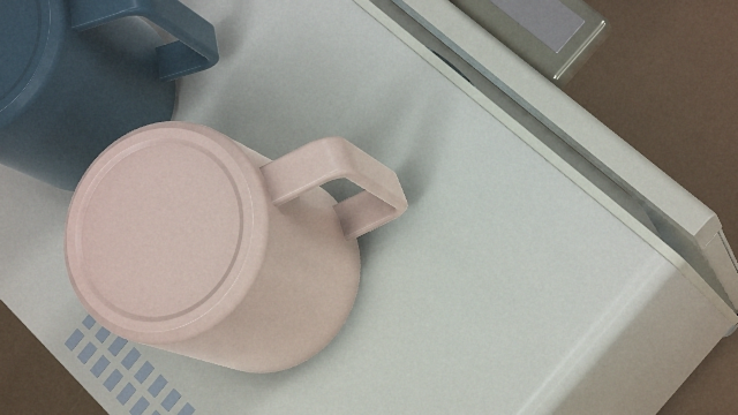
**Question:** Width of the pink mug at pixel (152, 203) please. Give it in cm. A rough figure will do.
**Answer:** 8 centimetres

